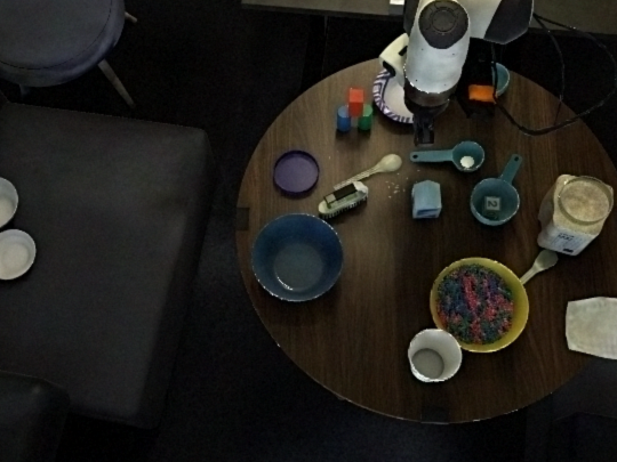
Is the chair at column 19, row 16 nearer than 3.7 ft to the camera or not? nope
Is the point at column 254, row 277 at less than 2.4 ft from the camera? nope
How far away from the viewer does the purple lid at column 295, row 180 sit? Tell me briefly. Its depth is about 5.0 ft.
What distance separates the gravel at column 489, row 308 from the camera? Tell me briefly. 4.6 ft, roughly.
